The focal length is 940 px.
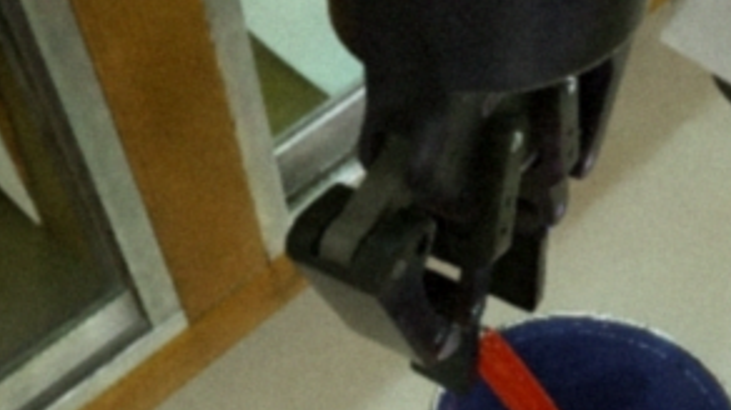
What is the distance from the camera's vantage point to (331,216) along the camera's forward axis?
22.3 centimetres

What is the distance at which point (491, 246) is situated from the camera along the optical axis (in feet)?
0.820

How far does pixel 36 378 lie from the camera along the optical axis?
0.986ft

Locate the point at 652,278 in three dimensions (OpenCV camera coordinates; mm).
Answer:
(136, 36, 464)

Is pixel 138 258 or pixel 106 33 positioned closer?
pixel 106 33

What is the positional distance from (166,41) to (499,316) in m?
0.241

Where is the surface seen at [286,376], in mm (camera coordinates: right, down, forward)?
(-38, 81, 439)

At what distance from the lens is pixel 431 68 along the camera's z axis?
0.205 meters

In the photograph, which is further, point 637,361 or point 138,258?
point 637,361

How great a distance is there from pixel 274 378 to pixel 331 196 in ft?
0.754

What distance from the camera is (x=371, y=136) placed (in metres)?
0.225

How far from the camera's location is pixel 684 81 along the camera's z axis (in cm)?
57.7

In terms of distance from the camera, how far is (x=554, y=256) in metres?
0.482

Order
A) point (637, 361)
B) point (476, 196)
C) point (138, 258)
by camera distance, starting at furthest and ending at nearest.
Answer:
point (637, 361) → point (138, 258) → point (476, 196)

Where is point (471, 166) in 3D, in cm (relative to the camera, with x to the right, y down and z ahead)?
(2.6, -0.9, 23.8)

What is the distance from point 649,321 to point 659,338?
0.401 feet

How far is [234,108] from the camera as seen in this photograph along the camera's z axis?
304 millimetres

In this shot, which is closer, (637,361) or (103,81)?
(103,81)

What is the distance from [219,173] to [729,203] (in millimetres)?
297

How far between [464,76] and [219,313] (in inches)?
6.71

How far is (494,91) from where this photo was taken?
0.207 metres

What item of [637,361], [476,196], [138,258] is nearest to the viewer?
[476,196]

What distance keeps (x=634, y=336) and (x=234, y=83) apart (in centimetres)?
16.2
